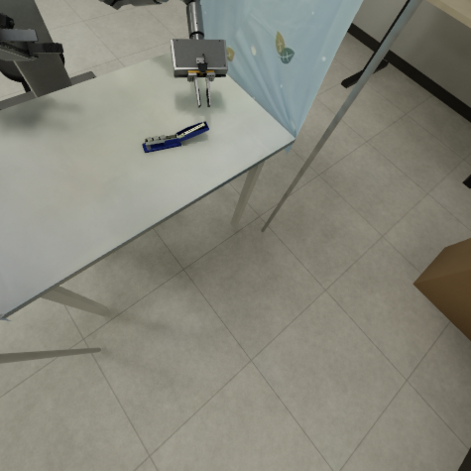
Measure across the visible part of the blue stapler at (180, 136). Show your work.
Physical size ~ 22.1 cm
Edges: (143, 148), (209, 128)
Apparent size = sqrt((209 - 143)**2 + (148 - 128)**2) = 69 px
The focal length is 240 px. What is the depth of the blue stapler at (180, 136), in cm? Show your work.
Distance = focal length * physical size / apparent size = 240 * 22.1 / 69 = 76.9 cm
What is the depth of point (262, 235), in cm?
154.8
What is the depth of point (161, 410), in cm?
113.6
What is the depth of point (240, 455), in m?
1.103
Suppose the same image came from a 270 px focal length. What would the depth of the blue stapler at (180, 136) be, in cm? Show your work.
Distance = focal length * physical size / apparent size = 270 * 22.1 / 69 = 86.5 cm
